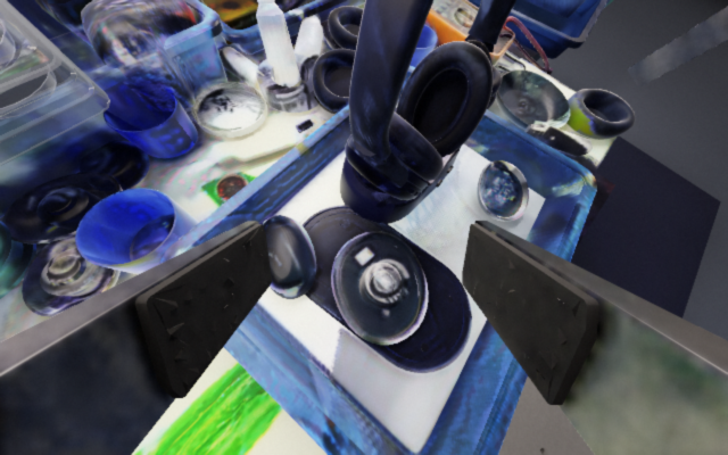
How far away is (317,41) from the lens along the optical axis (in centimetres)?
32.8

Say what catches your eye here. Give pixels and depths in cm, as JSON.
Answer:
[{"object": "blue cup", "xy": [176, 140], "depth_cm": 24.0}, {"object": "black oval speaker housing", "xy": [381, 269], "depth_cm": 19.3}, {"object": "black headphones", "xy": [435, 131], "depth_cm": 22.5}]

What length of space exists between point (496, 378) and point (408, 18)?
219 millimetres

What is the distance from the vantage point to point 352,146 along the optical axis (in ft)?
0.50

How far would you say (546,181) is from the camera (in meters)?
0.26

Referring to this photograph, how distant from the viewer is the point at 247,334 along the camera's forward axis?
154 mm

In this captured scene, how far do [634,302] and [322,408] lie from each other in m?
0.17

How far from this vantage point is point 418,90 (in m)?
0.20

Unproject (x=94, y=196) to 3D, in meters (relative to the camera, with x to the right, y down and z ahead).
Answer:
(-0.268, -0.031, 0.221)

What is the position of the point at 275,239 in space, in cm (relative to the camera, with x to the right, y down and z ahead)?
(-7.4, 1.0, 18.7)

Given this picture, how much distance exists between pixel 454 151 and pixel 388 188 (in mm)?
106

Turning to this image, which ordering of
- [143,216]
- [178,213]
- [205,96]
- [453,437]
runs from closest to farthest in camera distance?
1. [453,437]
2. [178,213]
3. [143,216]
4. [205,96]

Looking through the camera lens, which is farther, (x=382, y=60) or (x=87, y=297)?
(x=87, y=297)

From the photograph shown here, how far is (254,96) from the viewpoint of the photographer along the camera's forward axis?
30.0 cm

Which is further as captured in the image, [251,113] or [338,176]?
[251,113]

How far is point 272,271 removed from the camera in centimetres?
17.8

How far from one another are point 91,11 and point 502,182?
16.70 inches

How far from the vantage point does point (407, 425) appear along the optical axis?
167mm
